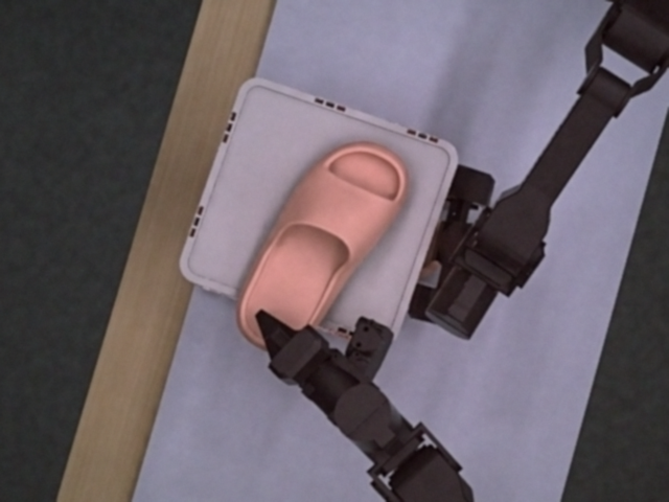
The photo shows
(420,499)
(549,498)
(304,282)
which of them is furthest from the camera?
(549,498)

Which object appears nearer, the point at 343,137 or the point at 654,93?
the point at 343,137

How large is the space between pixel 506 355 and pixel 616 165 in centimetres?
27.2

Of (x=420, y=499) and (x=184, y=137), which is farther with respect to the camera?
(x=184, y=137)

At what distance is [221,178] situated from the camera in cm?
167.0

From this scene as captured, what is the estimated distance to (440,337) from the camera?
6.008 ft

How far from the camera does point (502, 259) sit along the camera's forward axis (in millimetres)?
1563

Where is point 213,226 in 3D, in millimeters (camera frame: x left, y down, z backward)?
(135, -28, -1666)

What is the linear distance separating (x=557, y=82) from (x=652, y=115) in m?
0.125

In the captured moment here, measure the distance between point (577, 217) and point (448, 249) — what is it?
0.237 meters

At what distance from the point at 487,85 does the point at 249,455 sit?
1.787 feet

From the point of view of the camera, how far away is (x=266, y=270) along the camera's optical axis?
1.633 meters

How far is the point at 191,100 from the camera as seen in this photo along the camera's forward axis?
1870 mm

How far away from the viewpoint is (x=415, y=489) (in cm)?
150.5

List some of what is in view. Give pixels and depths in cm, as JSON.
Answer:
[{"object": "peach slipper", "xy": [359, 199], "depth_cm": 160.6}]

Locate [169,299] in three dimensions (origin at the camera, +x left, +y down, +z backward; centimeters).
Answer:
(20.5, 6.1, -185.2)

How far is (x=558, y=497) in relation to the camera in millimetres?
1819

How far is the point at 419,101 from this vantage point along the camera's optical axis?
72.90 inches
